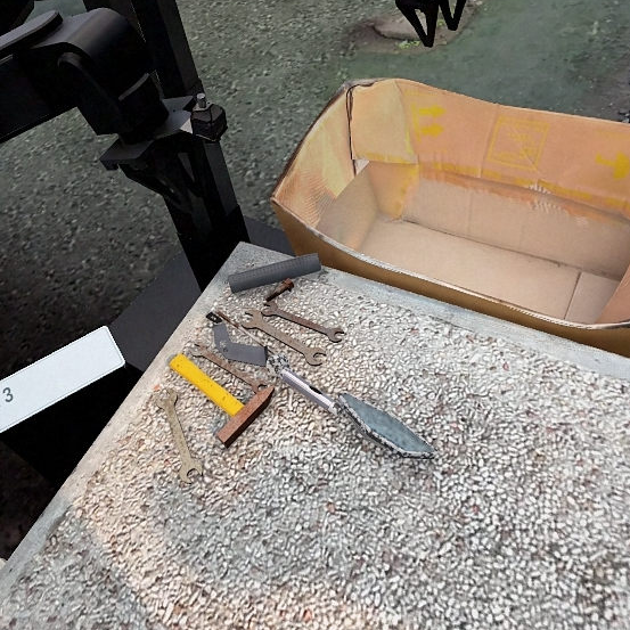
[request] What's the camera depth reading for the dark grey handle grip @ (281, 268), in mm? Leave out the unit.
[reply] 869
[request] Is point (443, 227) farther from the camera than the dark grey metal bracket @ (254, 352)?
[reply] Yes
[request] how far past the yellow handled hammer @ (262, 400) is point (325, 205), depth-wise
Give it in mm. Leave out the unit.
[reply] 306
